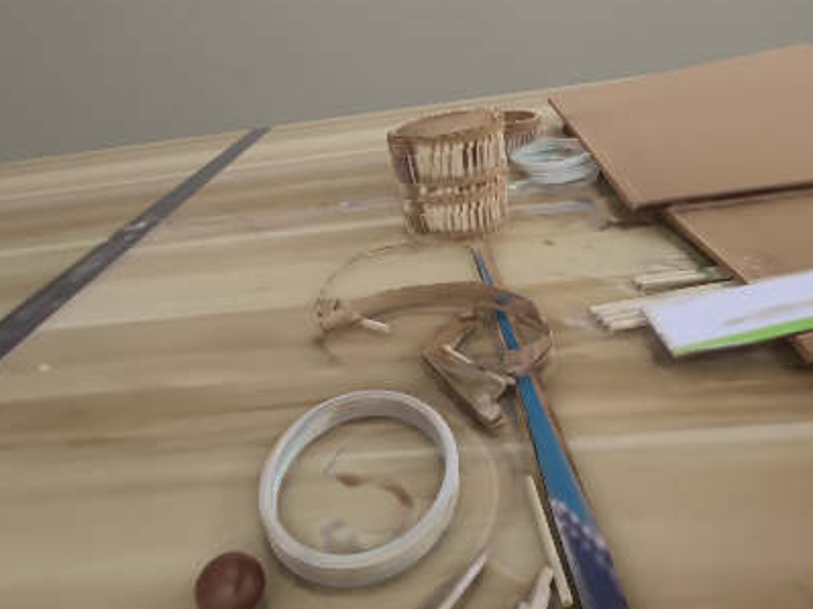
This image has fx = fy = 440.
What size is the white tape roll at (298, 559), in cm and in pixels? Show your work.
Physical span: about 9.0 cm
Edges: (258, 488), (457, 488)
Apparent span = 457 - 258 = 199 px
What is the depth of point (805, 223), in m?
0.313
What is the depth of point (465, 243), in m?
0.395
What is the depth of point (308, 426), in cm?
23.2
